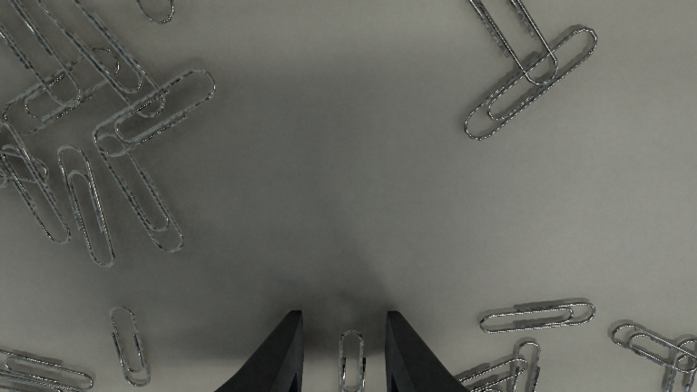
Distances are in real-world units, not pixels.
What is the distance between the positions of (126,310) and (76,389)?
3.3cm

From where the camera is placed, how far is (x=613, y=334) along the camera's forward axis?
0.107 metres

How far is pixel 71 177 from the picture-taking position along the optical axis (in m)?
0.086

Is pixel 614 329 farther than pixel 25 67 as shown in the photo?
Yes

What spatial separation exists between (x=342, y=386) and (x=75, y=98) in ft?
0.308

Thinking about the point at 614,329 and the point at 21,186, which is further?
the point at 614,329

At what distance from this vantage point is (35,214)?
90mm

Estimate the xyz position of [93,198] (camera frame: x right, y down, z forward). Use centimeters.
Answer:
(-5.3, 0.0, 8.7)

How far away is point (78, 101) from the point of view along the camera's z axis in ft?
0.261

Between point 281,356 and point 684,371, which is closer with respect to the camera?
point 281,356

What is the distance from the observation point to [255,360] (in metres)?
0.078

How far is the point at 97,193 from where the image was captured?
0.087m

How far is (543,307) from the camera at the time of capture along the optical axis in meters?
0.104

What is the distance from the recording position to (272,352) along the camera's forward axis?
0.266ft

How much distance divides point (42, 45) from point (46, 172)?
0.025 m

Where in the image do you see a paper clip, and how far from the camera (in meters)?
[361, 357], 0.111 meters

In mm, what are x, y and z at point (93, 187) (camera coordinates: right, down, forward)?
(-52, -2, 86)
